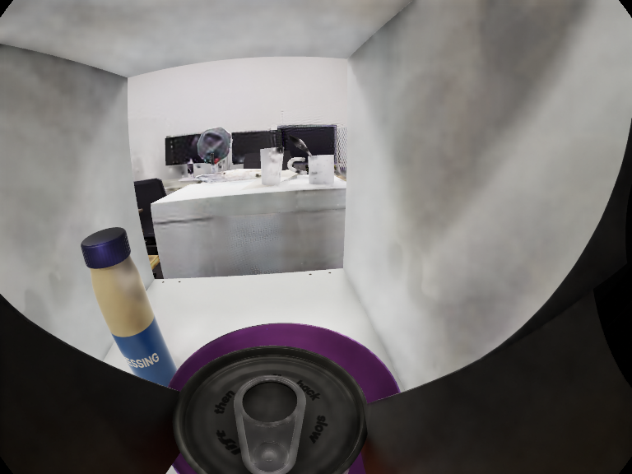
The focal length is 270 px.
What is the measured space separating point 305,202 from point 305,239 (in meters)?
0.091

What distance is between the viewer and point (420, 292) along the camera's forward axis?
0.196 m

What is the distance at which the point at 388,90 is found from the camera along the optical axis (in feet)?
0.715

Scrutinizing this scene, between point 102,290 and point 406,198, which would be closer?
point 102,290

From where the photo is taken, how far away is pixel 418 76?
165 mm

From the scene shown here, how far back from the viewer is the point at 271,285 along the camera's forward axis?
39.9 cm

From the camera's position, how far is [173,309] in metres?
0.330

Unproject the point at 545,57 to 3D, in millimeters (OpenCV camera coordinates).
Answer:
(95, -75, 62)

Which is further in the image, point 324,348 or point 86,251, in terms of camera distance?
point 324,348

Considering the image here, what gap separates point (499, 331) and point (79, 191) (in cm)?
38.5

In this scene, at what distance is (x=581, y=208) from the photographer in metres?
0.063

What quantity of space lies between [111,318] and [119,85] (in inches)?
12.90

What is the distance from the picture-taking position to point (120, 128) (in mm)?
285

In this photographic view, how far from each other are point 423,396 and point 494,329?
4.73 inches

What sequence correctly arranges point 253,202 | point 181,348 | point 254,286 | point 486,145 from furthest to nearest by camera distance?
point 253,202 > point 254,286 > point 181,348 > point 486,145

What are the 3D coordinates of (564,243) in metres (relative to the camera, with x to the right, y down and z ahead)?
(0.098, 0.002, 0.072)

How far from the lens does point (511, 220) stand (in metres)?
0.102
